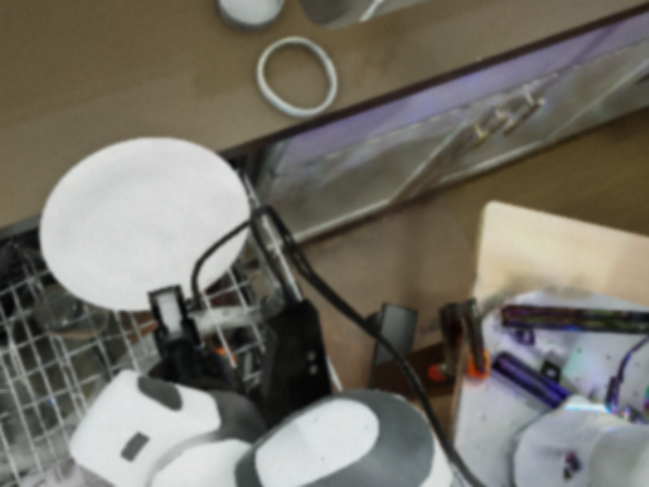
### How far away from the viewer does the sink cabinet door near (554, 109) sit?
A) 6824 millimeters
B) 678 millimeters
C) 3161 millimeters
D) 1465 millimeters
D) 1465 millimeters

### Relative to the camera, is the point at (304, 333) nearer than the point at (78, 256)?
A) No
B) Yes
B) Yes

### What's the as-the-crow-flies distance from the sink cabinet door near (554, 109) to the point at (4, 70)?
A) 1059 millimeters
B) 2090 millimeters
A) 1059 millimeters

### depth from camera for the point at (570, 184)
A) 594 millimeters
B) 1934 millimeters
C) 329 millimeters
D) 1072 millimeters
B) 1934 millimeters

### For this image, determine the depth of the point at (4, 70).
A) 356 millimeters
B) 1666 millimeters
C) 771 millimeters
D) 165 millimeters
C) 771 millimeters

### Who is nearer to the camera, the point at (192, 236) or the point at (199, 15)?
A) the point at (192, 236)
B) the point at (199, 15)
A) the point at (192, 236)

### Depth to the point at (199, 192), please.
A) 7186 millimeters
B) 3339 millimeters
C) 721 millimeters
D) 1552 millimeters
C) 721 millimeters

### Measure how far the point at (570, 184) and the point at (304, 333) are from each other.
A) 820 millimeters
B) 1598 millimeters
B) 1598 millimeters

